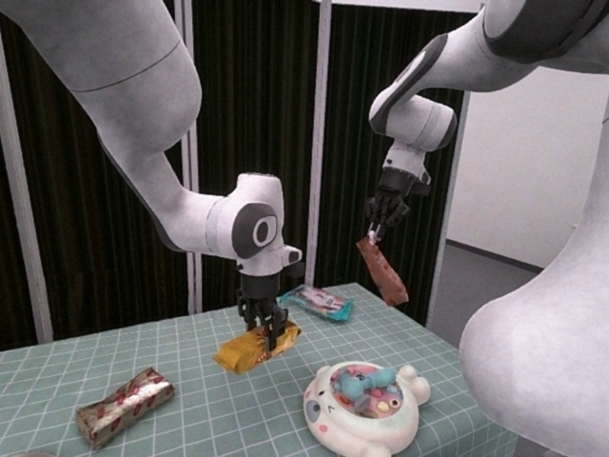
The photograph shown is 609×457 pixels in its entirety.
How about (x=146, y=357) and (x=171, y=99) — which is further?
(x=146, y=357)

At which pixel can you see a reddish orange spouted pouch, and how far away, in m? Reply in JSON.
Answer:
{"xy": [394, 288], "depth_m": 0.742}

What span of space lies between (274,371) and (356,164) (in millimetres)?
835

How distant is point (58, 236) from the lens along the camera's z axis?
0.867 metres

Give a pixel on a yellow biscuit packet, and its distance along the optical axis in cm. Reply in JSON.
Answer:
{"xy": [238, 350], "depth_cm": 55.6}

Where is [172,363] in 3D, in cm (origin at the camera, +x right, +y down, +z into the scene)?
(-31.2, 31.7, 69.4)

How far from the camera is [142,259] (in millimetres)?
972

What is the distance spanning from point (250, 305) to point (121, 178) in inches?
24.68

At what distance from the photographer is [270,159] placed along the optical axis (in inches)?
43.36

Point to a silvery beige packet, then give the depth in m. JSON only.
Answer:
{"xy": [111, 412], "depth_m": 0.520}

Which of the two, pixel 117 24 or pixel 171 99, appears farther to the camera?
pixel 171 99

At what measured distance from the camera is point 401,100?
578 mm

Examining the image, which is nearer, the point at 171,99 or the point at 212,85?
the point at 171,99

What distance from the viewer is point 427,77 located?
0.499 m

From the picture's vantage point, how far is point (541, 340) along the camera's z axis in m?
0.208

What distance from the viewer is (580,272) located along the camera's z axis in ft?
0.707

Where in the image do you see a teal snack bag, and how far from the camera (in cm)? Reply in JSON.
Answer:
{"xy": [306, 296], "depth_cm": 98.8}

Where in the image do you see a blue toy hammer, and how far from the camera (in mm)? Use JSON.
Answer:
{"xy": [359, 398], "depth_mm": 530}

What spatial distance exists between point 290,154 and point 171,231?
0.762 metres

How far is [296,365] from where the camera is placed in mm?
716

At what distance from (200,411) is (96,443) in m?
0.168

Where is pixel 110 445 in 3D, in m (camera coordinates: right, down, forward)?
(-0.328, 0.366, 0.495)
